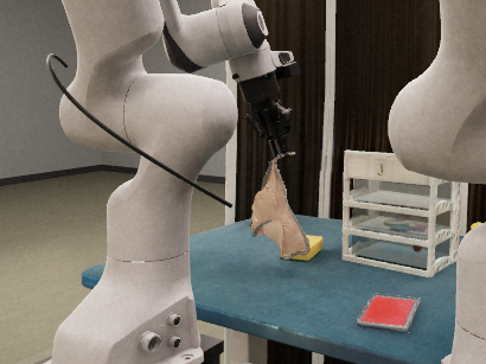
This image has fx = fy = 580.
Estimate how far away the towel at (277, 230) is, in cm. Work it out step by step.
Real size: about 17.5 cm
Edge pixels: (263, 178), (286, 259)
Apparent size = sqrt((286 - 263)^2 + (259 - 178)^2) = 84 px
Depth = focal length * real size / apparent size = 580 * 17.5 / 84 = 120.8 cm
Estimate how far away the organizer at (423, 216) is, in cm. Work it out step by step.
Real size: about 25.6 cm
Edge pixels: (342, 212), (459, 216)
Apparent size = sqrt((459 - 342)^2 + (216 - 212)^2) = 117 px
Depth = focal length * real size / apparent size = 580 * 25.6 / 117 = 126.9 cm
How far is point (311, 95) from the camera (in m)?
1.97
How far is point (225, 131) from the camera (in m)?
0.76
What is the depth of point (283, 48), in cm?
182.1
